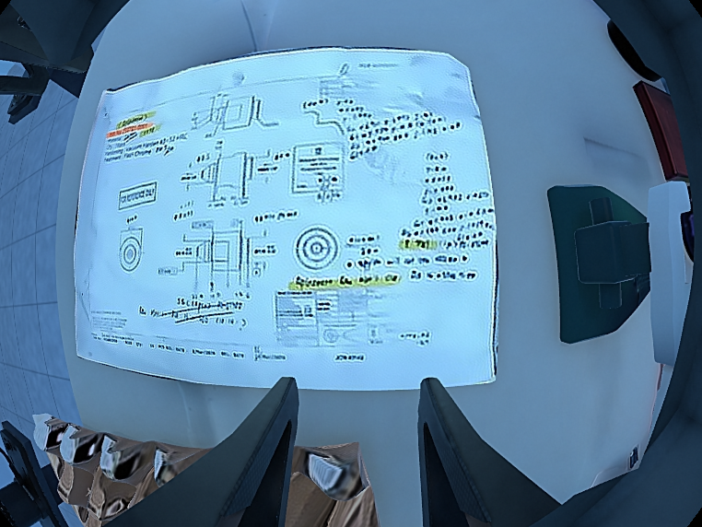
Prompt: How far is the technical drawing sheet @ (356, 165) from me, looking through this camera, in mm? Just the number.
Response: 158

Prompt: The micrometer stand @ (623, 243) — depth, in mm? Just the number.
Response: 107

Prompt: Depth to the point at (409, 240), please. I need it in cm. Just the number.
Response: 15.6

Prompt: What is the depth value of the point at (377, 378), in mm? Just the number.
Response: 152

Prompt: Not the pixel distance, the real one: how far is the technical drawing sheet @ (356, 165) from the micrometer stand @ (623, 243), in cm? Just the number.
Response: 15.4

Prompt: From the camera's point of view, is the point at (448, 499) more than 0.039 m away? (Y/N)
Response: Y.

